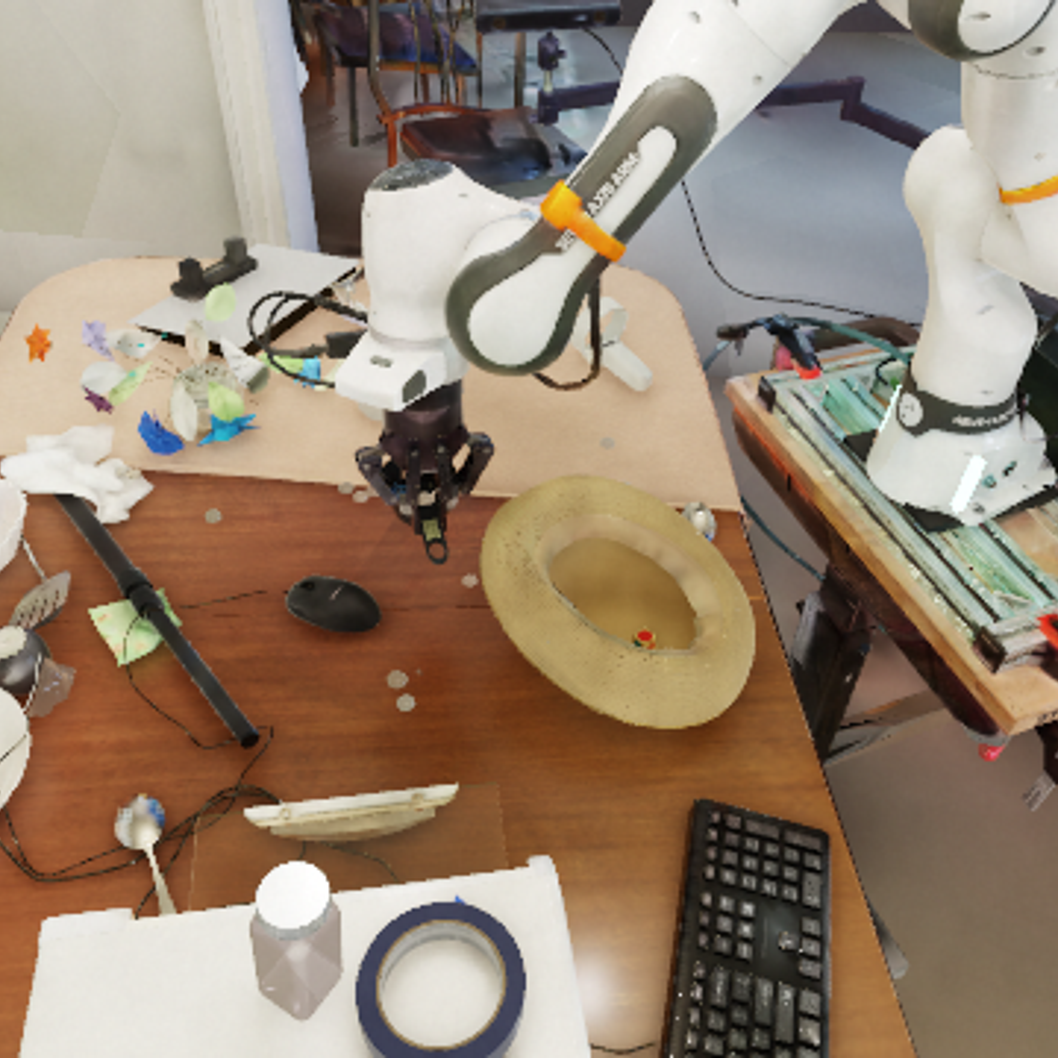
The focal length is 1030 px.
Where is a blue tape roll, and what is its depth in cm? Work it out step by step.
Position in the image: (468, 921)
Edge pixels: (355, 975), (525, 975)
Size in the image = 525 - 355 = 170 px
Real size ≈ 10.7 cm
Distance = focal length * real size / size in the image = 1030 * 10.7 / 170 = 64.8 cm
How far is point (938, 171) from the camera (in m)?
1.00
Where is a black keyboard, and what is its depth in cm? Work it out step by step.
Position in the image: (780, 947)
Edge pixels: (676, 928), (831, 932)
Size in the image = sqrt((831 - 676)^2 + (932 - 928)^2) = 155 px
Real size ≈ 14.1 cm
Distance = focal length * real size / size in the image = 1030 * 14.1 / 155 = 93.7 cm
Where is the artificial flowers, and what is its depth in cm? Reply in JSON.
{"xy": [224, 407], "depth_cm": 136.0}
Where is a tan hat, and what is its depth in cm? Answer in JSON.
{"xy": [609, 583], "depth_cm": 120.8}
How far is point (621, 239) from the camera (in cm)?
75.6
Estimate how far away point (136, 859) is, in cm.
94.1
